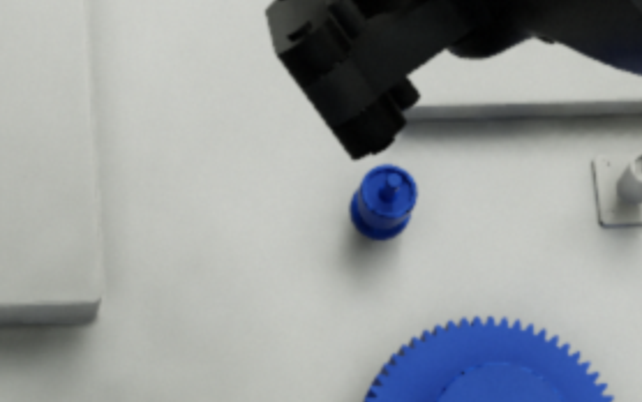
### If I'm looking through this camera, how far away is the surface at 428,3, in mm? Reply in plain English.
I'd say 583 mm.

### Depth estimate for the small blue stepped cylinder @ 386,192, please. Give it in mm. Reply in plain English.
I'd estimate 765 mm.

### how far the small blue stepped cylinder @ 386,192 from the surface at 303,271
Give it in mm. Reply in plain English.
It's about 28 mm.

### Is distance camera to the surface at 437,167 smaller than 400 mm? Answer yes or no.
No.

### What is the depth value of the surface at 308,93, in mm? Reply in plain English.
Around 587 mm.

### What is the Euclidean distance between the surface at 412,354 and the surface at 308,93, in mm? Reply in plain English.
Straight line: 183 mm.

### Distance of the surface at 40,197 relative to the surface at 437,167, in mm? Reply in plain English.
Around 98 mm, point to point.

